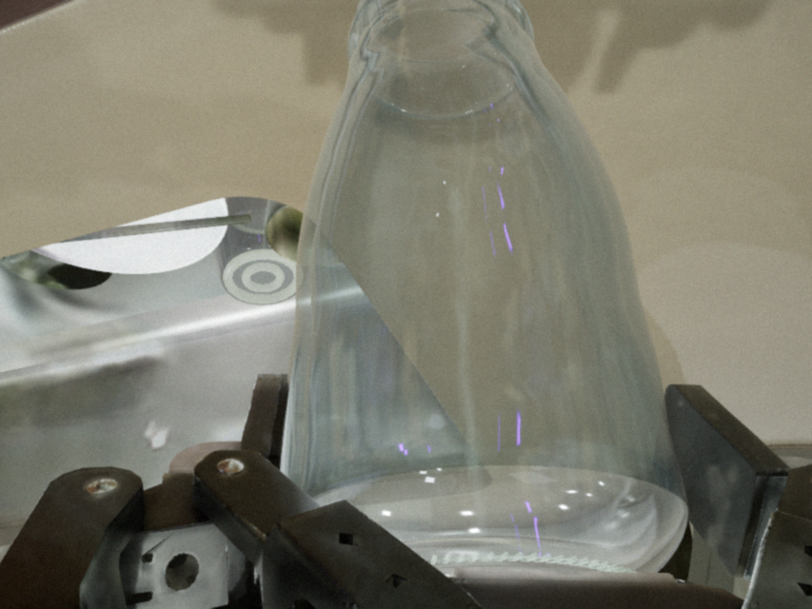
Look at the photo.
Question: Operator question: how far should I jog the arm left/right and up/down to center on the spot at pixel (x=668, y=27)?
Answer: Right by 7.1 centimeters and up by 8.5 centimeters

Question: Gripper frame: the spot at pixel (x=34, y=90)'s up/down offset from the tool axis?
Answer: Up by 6.5 centimeters

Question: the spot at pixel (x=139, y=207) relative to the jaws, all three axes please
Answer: Left by 11.2 centimeters, up by 1.8 centimeters and forward by 14.3 centimeters

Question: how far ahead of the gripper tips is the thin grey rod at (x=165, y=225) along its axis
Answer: 34.4 centimeters

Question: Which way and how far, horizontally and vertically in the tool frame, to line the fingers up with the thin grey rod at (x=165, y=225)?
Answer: Left by 15.0 centimeters and down by 3.1 centimeters

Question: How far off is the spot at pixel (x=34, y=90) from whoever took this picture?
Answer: 25.1 centimeters

